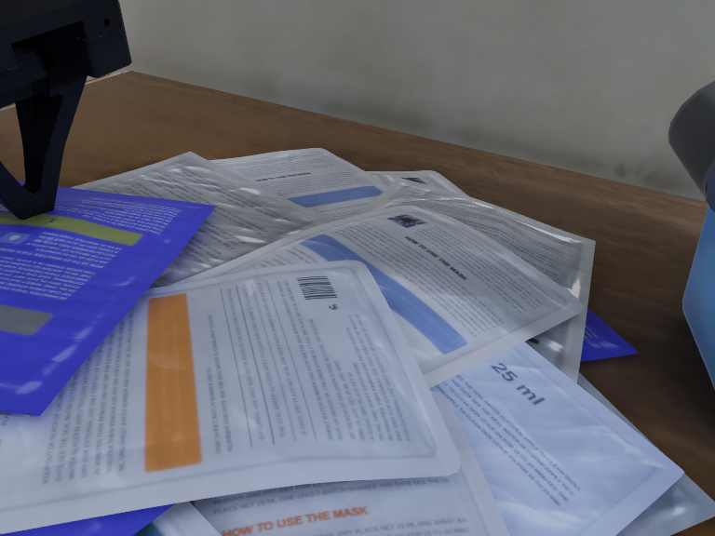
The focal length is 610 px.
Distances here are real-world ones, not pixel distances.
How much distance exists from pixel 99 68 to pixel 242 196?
12.4 cm

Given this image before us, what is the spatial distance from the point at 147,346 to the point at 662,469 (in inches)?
7.11

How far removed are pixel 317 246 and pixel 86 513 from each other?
0.16 m

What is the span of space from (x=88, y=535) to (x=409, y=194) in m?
0.26

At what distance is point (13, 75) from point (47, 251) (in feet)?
0.23

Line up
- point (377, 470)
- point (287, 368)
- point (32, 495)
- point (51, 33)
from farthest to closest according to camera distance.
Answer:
point (51, 33) > point (287, 368) > point (377, 470) > point (32, 495)

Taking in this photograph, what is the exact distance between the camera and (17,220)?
27.2 centimetres

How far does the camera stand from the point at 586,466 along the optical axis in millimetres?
201

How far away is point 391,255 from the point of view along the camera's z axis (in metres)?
0.28

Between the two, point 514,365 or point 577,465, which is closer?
point 577,465

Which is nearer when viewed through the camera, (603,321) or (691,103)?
(691,103)

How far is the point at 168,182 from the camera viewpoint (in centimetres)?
34.4

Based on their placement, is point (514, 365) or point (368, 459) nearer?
point (368, 459)

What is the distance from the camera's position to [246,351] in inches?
8.16

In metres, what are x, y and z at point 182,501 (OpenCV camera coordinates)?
(-0.044, 0.059, 0.155)

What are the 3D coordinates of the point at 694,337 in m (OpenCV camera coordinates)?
(0.162, 0.033, 0.294)

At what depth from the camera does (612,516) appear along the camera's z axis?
0.19 m

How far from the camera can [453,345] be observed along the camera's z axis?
0.24 meters

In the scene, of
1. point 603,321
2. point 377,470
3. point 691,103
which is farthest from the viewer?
point 603,321

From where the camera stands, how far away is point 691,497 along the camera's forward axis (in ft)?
0.69

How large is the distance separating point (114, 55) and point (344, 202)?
0.17 m

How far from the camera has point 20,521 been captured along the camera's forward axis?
14.7 centimetres

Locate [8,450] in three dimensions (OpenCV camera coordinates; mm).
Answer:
(-93, 49, 163)
